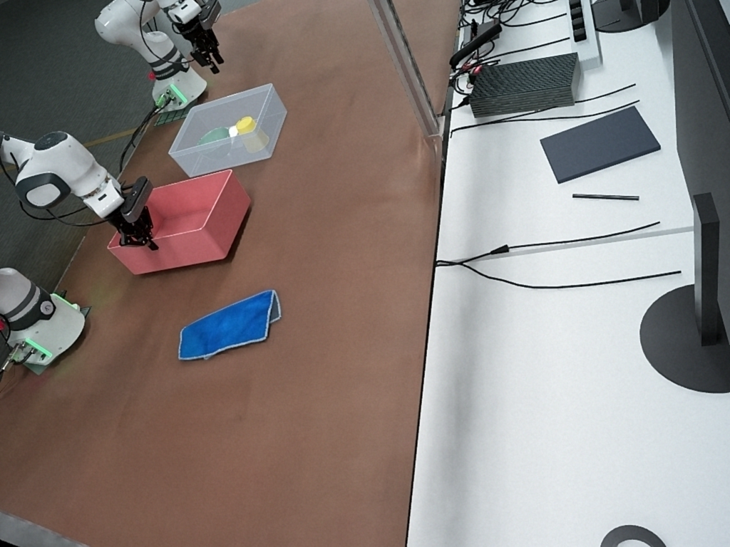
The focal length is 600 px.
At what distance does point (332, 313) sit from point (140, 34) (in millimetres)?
1316

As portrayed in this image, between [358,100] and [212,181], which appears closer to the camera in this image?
[212,181]

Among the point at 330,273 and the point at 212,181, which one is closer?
the point at 330,273

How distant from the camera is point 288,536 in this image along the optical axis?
102.2 cm

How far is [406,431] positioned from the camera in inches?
41.56

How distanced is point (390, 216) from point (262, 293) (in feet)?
1.149

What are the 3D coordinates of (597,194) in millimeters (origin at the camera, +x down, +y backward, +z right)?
(-158, -1210, 466)

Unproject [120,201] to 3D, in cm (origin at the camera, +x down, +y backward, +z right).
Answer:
(-16.1, -134.6, -54.4)

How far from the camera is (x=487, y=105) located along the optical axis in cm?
148.7

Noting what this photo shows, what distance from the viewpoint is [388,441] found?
3.471 feet

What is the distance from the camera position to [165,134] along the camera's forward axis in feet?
7.133

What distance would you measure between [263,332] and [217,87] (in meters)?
1.277

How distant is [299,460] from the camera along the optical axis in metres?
1.107

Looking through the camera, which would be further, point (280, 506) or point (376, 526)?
point (280, 506)

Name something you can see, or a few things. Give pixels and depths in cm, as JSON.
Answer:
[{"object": "blue cloth", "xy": [198, 344], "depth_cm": 139.1}, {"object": "translucent box", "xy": [261, 136], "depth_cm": 175.3}, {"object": "pink box", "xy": [201, 236], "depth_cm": 147.2}]

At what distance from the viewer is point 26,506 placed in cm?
130.8

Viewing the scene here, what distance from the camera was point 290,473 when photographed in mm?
1096

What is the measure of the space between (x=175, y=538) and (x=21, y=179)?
81.0 cm
